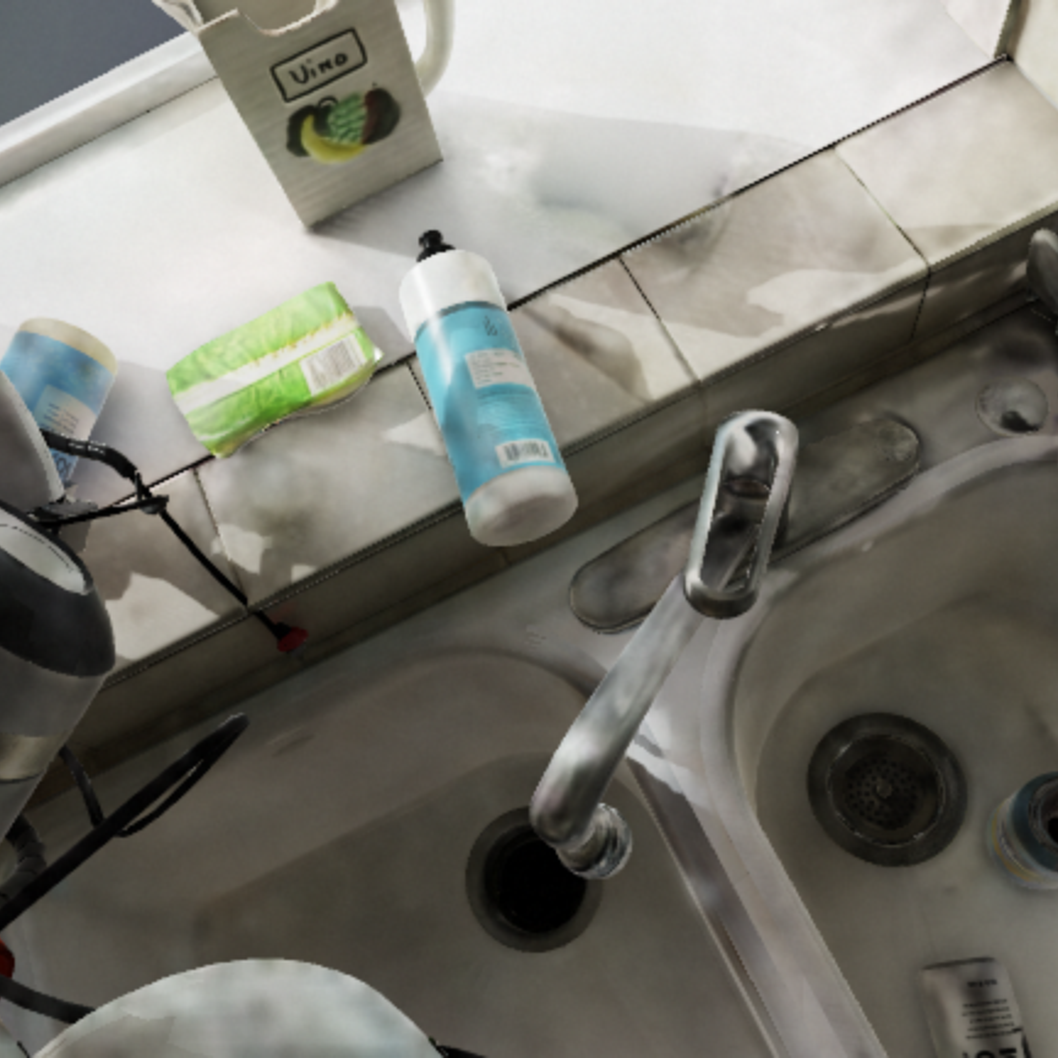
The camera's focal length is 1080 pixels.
From one end to the other, the green packet is roughly 129 mm.
To grasp the blue-labelled bottle at pixel (481, 395), the gripper must open about 60 mm.
The range from the camera to the blue-labelled bottle at pixel (481, 395) is 607 mm.
Judging from the image, the blue-labelled bottle at pixel (481, 395) is about 182 mm long.
